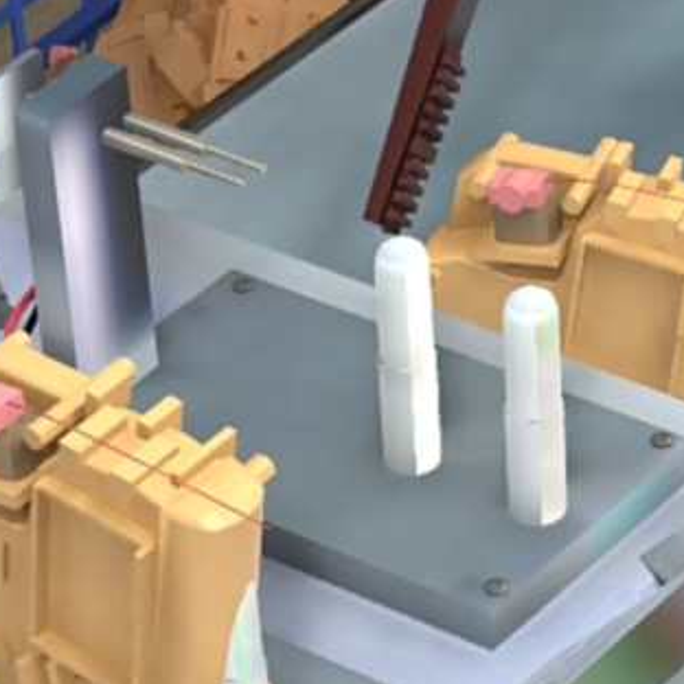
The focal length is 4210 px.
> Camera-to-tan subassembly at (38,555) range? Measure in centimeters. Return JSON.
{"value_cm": 76.7}
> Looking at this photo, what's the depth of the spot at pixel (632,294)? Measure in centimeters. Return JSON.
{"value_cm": 96.0}
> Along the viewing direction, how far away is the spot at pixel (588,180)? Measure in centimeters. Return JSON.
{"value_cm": 94.5}
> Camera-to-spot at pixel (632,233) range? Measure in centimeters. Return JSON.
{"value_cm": 95.0}
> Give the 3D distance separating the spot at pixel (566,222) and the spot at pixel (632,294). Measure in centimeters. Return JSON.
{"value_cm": 2.4}
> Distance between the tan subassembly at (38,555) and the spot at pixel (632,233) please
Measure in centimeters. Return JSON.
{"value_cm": 22.8}
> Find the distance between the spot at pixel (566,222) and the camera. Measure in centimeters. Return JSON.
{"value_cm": 97.0}
